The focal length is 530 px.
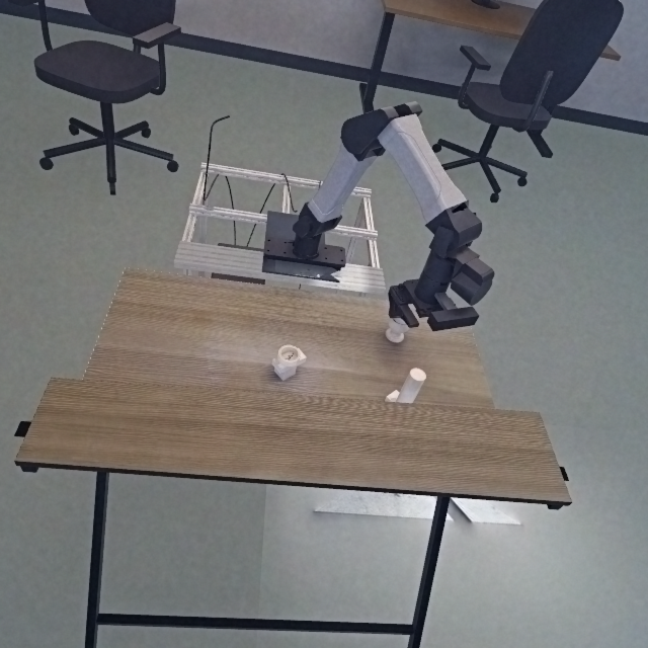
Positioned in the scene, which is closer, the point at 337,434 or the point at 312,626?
the point at 337,434

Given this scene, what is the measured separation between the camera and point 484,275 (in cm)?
89.6

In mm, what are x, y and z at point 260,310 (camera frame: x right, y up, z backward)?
(-138, 30, -1150)

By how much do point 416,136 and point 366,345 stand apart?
1.446 feet

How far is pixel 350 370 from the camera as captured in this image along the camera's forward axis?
3.541ft

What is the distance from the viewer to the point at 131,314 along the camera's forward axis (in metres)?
1.072

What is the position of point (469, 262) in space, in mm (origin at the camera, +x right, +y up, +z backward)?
(251, 106, -911)

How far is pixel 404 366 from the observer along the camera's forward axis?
111.5cm

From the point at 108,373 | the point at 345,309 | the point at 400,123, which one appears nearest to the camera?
the point at 400,123

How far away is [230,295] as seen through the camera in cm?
116.4

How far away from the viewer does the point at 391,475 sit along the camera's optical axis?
78.0cm

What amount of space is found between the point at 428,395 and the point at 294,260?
0.454 meters

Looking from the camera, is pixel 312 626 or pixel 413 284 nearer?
pixel 413 284

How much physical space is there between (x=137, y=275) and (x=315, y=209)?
41.6 cm

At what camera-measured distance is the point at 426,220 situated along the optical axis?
36.10 inches

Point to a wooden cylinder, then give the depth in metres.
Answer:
(409,385), 0.947 metres

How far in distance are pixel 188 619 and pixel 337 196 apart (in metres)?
1.033

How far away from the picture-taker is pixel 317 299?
1.209 meters
